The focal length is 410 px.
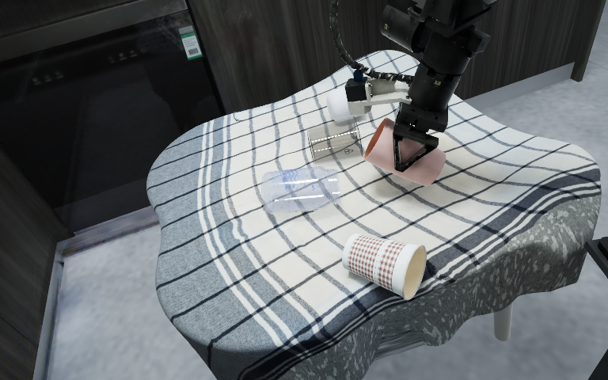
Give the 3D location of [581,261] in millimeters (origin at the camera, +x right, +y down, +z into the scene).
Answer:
(396, 102, 588)

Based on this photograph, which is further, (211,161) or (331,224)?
(211,161)

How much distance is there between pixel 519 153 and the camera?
68.6 cm

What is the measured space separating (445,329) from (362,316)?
16.5 cm

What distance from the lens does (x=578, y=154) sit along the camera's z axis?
631 millimetres

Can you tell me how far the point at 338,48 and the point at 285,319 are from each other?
0.364m

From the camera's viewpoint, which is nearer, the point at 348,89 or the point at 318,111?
the point at 348,89

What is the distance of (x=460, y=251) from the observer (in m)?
0.573

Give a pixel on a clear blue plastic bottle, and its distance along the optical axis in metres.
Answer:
(311,181), 0.638 metres

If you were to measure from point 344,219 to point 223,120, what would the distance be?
17.19 inches

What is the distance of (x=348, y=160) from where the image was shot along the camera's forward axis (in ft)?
2.532

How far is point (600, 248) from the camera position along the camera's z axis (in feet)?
1.727

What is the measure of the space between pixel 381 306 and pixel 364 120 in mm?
421

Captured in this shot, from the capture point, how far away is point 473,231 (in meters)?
0.593

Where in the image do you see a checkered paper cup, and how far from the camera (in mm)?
(362, 255), 533 mm

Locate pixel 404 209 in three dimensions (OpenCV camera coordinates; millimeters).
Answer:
(158, 31, 650)

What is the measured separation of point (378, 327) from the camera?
600 millimetres

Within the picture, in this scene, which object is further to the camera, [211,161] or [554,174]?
[211,161]

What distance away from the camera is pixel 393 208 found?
65.4cm

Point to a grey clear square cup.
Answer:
(343, 147)
